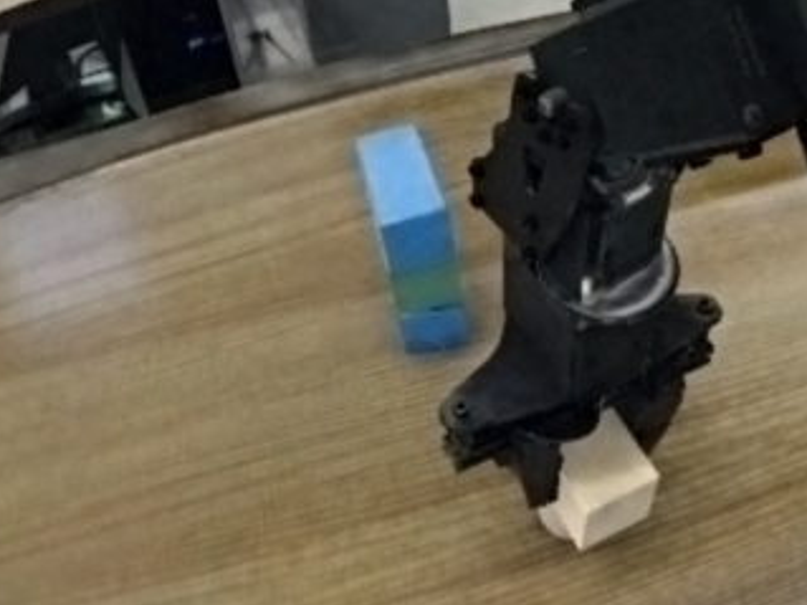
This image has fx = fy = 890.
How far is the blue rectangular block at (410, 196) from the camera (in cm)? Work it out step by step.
Physical span ≈ 2.9 cm
Edge pixels: (371, 207), (442, 188)
Span in the image = √((442 - 371)² + (207 - 188)²) = 73 px
Distance from the camera = focal length × physical span / span in the image = 890 × 2.9 / 73 = 35.4 cm
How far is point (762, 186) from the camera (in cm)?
46.8
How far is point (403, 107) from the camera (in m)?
0.531
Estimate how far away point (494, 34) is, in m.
0.558
